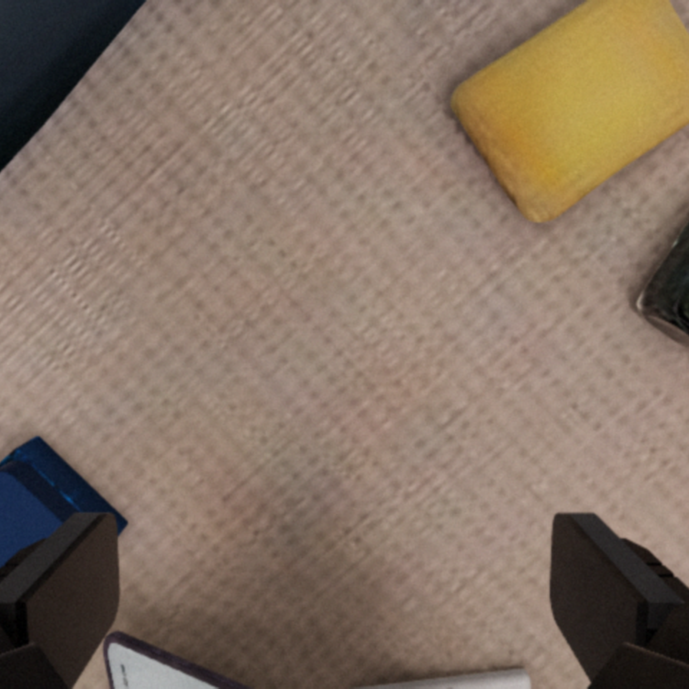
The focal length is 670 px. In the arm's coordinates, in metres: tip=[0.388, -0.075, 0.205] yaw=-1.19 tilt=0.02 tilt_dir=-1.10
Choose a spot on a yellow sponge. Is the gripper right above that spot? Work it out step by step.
Yellow sponge: pixel (592, 125)
Where the gripper would land: (330, 380)
Error right in the picture ~ 0.115 m
Error up in the picture ~ 0.119 m
Picture right, in the arm's axes = (cos(yaw), sin(yaw)) = (cos(-1.19), sin(-1.19)) = (0.372, -0.928)
Picture up, in the arm's axes = (-sin(yaw), cos(yaw)) = (0.928, 0.372)
Move = error right * picture right + error up * picture up = 0.115 * (0.372, -0.928) + 0.119 * (0.928, 0.372) = (0.153, -0.062) m
Goal = tip + move = (0.388, -0.075) + (0.153, -0.062) = (0.541, -0.137) m
Length of the move = sqrt(0.153**2 + (-0.062)**2) = 0.165 m
Lined up (within 0.02 m)? 0.165 >= 0.02, so no
